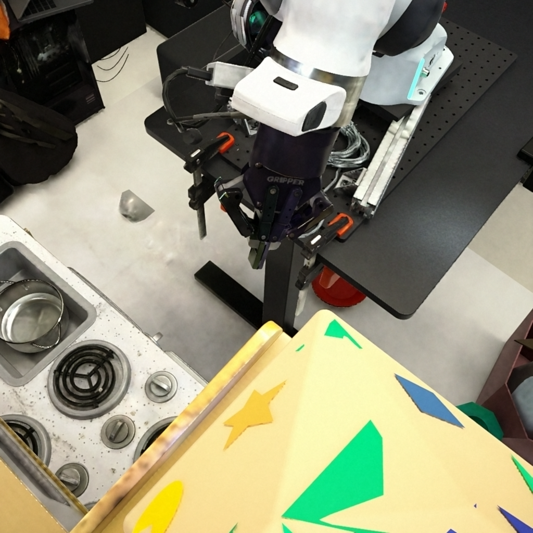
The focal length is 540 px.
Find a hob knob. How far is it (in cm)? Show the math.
Position in the image: (118, 427)
Edges: (117, 419), (117, 443)
Size in pixels = 443 - 419 = 24 px
True size ≈ 3.6 cm
Depth = focal length · true size / size in pixels = 540 · 3.6 / 24 = 81.0 cm
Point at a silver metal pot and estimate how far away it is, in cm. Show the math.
Position in the image: (28, 322)
Edges: (34, 278), (34, 352)
Size in pixels = 352 - 278 = 74 px
True size ≈ 13.4 cm
Depth = focal length · true size / size in pixels = 540 · 13.4 / 74 = 97.8 cm
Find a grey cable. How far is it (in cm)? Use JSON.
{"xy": [348, 134], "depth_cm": 96.6}
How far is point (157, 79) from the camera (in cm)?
208.0
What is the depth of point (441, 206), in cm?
92.8
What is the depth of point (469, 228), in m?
0.907
